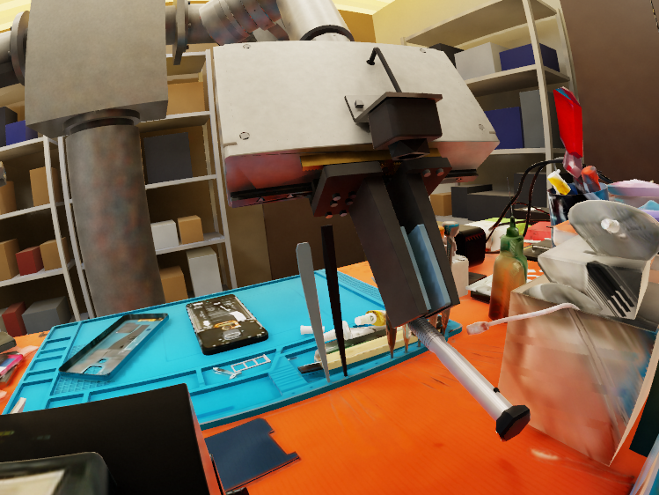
point (301, 192) distance to camera: 17.4 centimeters
camera range to point (91, 117): 49.9 centimeters
point (131, 490) or the grey screwdriver near (466, 373) in front: Point (131, 490)
depth order point (288, 358) vs point (403, 211) - farther: Point (288, 358)
sensor-to-point (336, 121) distance: 16.0 centimeters
point (596, 201) camera distance: 16.6 centimeters
